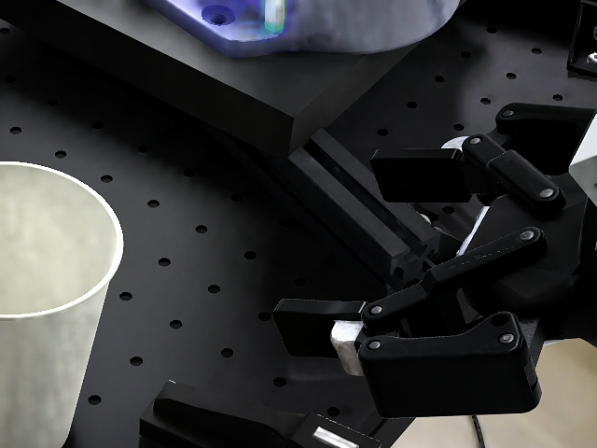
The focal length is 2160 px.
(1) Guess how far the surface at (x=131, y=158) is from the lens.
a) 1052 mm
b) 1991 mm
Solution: a
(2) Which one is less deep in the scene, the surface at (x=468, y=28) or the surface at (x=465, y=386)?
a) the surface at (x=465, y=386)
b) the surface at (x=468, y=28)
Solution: a
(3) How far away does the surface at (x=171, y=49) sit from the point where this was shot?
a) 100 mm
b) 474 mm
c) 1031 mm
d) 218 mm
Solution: c
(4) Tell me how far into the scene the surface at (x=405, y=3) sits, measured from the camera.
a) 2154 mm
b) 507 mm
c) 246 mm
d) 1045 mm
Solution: d
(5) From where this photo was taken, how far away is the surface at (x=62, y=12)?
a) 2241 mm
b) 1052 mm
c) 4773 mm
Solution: b
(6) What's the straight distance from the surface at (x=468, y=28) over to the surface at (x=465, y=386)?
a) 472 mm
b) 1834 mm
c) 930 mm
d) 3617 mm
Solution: a
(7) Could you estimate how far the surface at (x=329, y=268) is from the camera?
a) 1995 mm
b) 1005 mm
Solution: b
